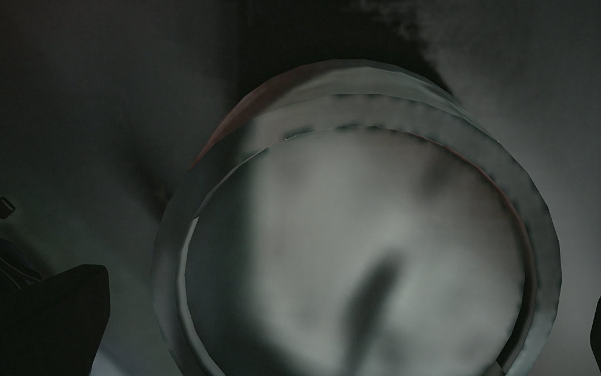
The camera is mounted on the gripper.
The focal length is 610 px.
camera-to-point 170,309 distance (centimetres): 11.4
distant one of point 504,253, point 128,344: point 128,344
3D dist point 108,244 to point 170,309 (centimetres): 5.7
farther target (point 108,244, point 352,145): point 108,244
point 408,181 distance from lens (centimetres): 10.7
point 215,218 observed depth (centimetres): 11.1
